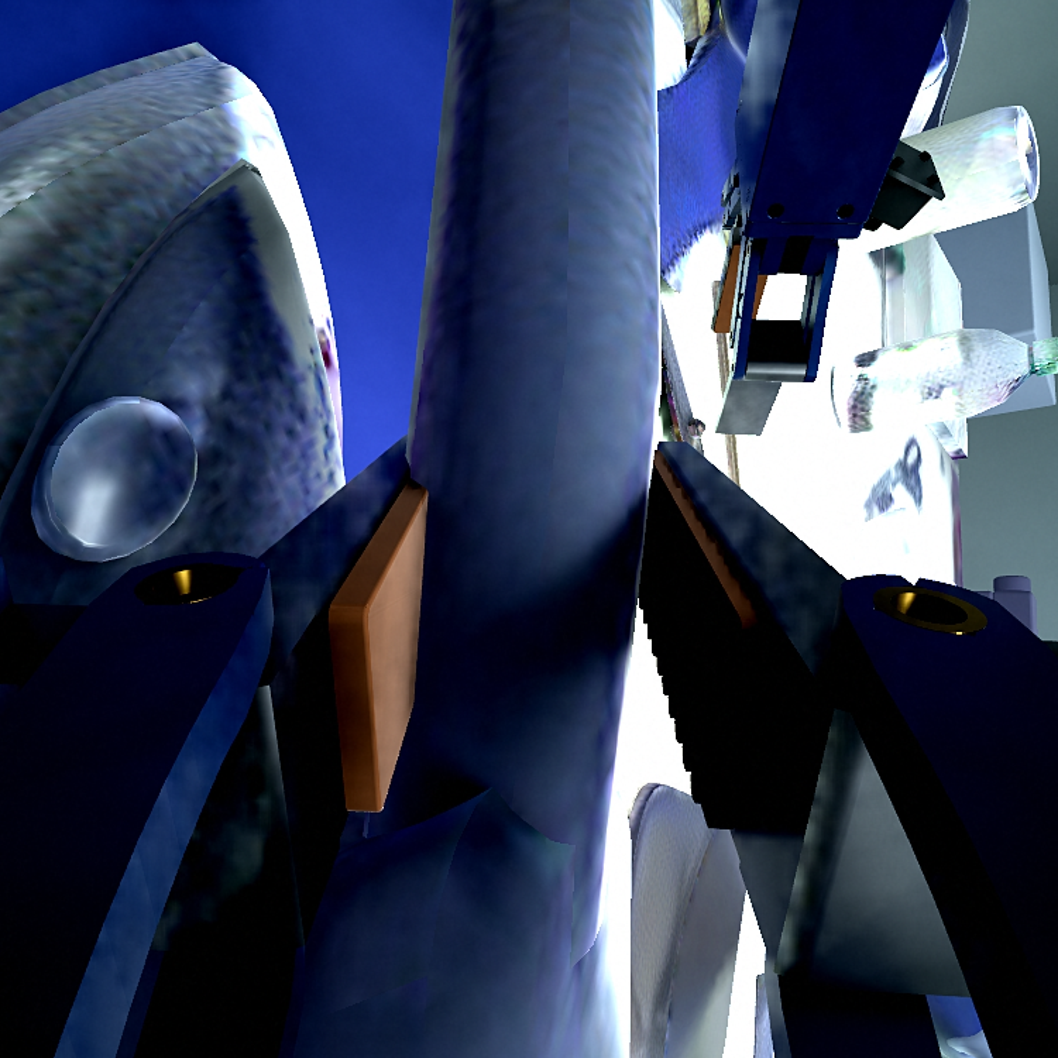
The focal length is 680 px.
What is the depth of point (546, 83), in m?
0.088
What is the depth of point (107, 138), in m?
0.132
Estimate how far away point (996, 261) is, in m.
1.589
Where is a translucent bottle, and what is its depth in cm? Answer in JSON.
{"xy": [985, 364], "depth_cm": 59.6}
